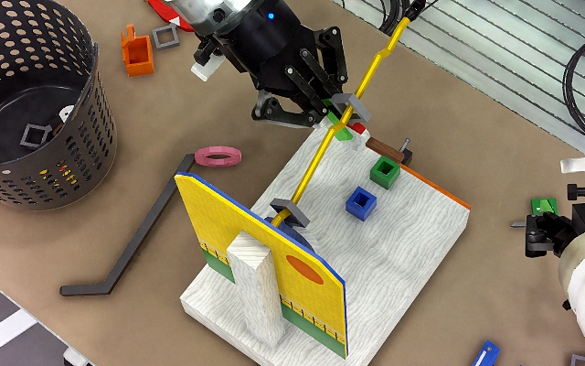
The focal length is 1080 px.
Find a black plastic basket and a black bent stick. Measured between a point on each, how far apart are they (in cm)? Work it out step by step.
Black plastic basket: pixel (31, 97), depth ~ 150.3 cm
Black bent stick: pixel (143, 235), depth ~ 138.6 cm
Offset in the image plane ~ 25.3 cm
Depth offset = 150.3 - 138.6 = 11.7 cm
Straight-line distance = sqrt(offset in the image plane**2 + depth offset**2) = sqrt(25.3**2 + 11.7**2) = 27.9 cm
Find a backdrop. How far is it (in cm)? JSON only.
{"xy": [323, 298], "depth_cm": 107.9}
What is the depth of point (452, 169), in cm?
143.0
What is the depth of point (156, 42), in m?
1.526
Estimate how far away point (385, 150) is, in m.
1.100
